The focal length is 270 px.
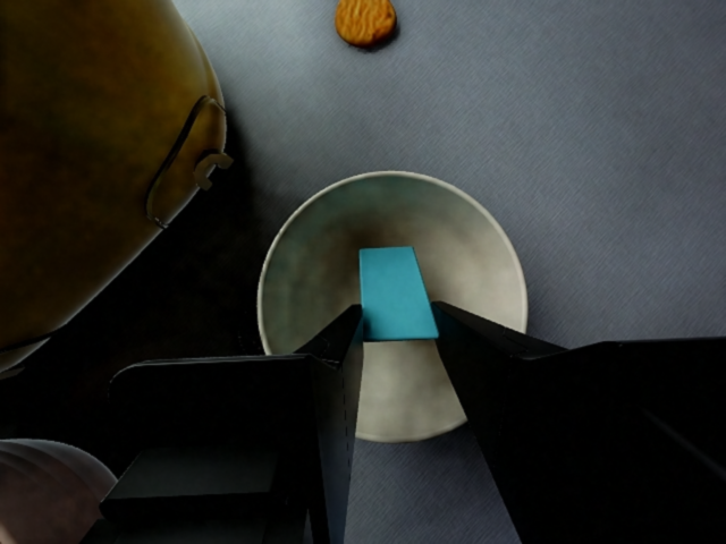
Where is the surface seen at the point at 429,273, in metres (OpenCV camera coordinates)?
(0.041, 0.001, 0.169)

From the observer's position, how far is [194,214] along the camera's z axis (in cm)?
18.6

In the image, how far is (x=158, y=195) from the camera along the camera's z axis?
14.0cm

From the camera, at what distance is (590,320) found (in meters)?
0.177

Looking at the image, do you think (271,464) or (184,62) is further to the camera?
(184,62)

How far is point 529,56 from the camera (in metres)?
0.194

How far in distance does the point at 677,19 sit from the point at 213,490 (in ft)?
1.181

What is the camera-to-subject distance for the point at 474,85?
19.3cm

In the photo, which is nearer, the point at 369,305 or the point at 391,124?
the point at 369,305

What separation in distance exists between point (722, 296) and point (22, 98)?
35.2 cm

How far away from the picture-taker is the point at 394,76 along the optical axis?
0.635 ft

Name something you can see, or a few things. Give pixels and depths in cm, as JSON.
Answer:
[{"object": "golden-brown cookie", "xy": [352, 18], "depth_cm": 19.0}]

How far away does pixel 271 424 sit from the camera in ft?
0.133

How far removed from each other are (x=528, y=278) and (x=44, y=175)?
0.239 m

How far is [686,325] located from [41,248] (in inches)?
13.81

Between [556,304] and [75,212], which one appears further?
[556,304]

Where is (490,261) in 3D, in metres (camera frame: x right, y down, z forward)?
(0.063, -0.005, 0.135)

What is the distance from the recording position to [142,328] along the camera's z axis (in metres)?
0.179
